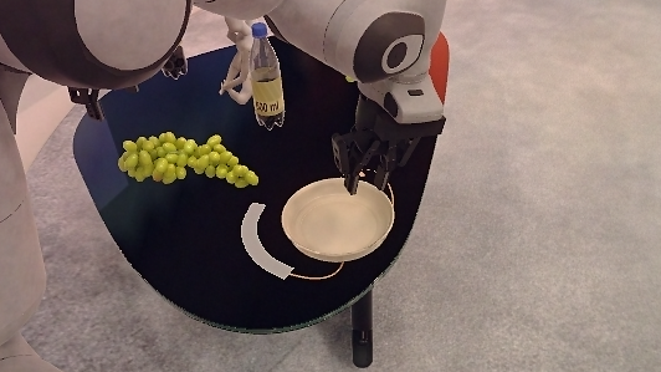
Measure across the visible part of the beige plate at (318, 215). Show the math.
Physical size ~ 19.5 cm
Edges: (282, 220), (393, 220)
Apparent size = 393 - 282 = 111 px
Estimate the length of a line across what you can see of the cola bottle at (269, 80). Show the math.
Physical size ~ 6.1 cm
Edges: (251, 83), (280, 79)
Apparent size = sqrt((280 - 251)**2 + (83 - 79)**2) = 29 px
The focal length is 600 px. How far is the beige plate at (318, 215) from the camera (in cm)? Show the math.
Depth = focal length * physical size / apparent size = 600 * 19.5 / 111 = 105.4 cm
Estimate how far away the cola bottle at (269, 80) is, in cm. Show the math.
Depth = focal length * physical size / apparent size = 600 * 6.1 / 29 = 126.2 cm
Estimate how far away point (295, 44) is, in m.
0.714
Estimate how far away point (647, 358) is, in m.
1.289
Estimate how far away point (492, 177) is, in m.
1.771
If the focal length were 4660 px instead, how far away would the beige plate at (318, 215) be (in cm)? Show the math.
Depth = focal length * physical size / apparent size = 4660 * 19.5 / 111 = 818.6 cm
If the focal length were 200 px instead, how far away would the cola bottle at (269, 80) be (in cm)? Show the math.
Depth = focal length * physical size / apparent size = 200 * 6.1 / 29 = 42.1 cm
